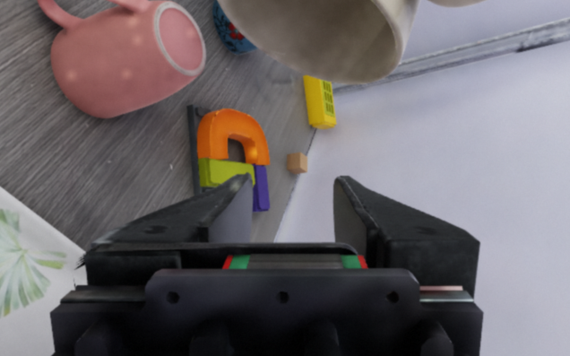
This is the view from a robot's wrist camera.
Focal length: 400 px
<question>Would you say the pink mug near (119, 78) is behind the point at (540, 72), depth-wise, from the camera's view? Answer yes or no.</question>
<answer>no</answer>
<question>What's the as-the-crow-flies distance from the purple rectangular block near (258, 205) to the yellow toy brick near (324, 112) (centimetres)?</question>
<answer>30.6 cm</answer>
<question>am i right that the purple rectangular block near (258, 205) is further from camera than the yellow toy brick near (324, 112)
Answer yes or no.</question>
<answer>no</answer>
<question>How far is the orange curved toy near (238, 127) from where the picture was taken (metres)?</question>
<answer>0.525 m</answer>
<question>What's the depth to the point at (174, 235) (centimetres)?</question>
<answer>9.3 cm</answer>
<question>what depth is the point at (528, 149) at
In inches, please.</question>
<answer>22.3 in</answer>
